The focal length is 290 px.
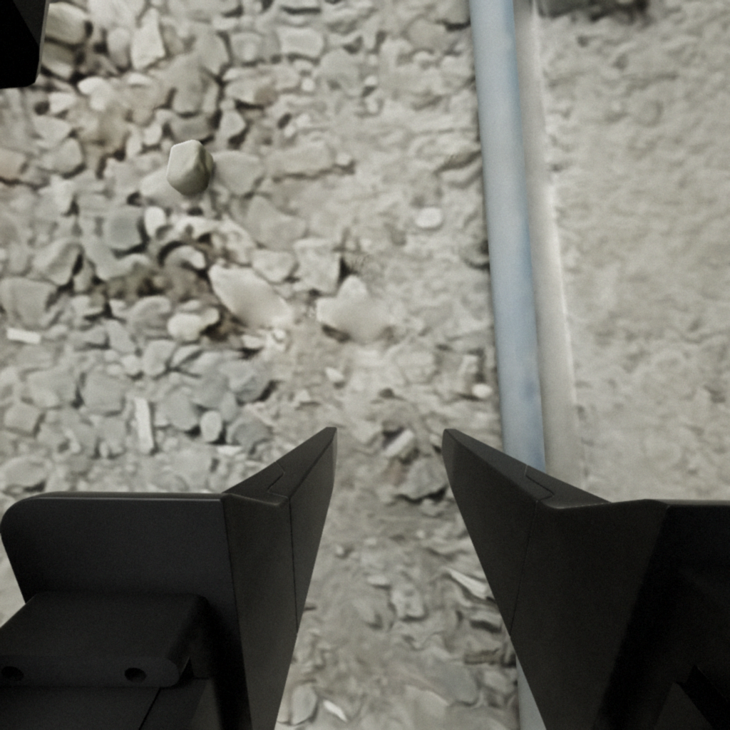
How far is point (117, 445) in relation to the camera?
182mm

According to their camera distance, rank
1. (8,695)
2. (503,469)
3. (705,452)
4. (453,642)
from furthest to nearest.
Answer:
1. (453,642)
2. (705,452)
3. (503,469)
4. (8,695)

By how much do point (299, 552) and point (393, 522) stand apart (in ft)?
0.42

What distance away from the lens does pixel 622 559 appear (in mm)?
41

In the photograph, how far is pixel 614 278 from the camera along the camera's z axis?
5.89 inches

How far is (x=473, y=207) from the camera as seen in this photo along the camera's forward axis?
0.16m

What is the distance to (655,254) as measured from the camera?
0.484 feet

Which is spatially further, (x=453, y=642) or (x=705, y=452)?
(x=453, y=642)

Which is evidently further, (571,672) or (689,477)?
(689,477)

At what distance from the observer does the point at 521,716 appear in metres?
0.16

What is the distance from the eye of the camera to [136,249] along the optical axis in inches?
7.01

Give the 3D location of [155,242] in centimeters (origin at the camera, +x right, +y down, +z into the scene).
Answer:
(-12.5, -7.3, 17.3)

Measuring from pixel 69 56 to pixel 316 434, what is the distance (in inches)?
11.57

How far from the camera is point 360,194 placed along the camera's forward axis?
0.17 meters

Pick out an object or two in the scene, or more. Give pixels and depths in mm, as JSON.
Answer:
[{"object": "pale pebble", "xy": [182, 171], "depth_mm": 161}, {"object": "blue pipe", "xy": [486, 26], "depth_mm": 137}]

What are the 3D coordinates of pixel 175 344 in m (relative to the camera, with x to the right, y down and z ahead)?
(-0.113, -0.012, 0.173)

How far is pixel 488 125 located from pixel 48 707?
0.21 metres

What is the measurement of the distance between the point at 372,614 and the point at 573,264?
232mm
